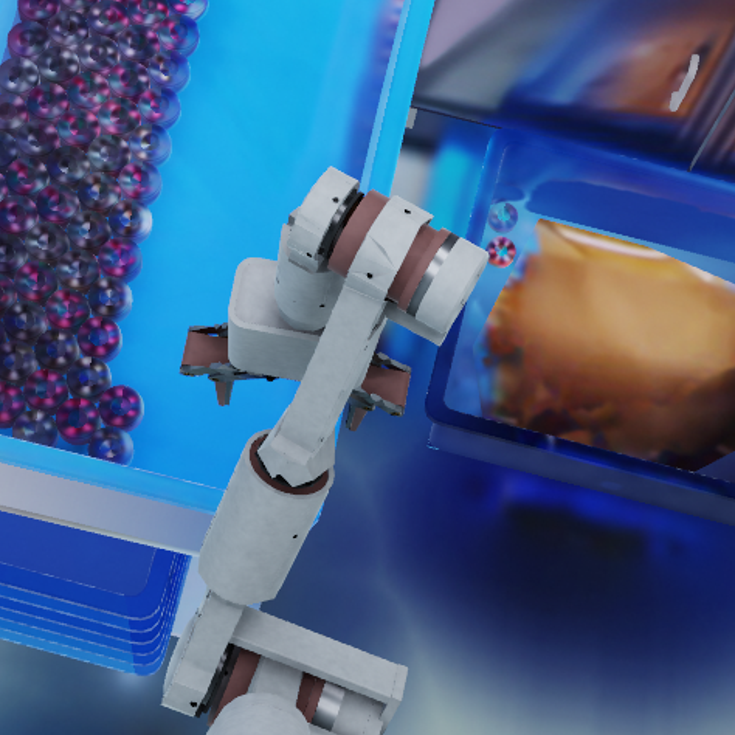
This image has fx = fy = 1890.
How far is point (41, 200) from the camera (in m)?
1.519
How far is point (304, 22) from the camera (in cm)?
159.1
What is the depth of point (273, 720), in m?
1.066
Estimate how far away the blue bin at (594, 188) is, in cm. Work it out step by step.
Actual size: about 37.3 cm
Opposite edges: (617, 496), (697, 174)
Size in the image = sqrt((697 - 617)^2 + (496 - 174)^2) = 332 px
Depth = focal length * actual size / size in the image = 1890 * 37.3 / 332 = 212.3 cm
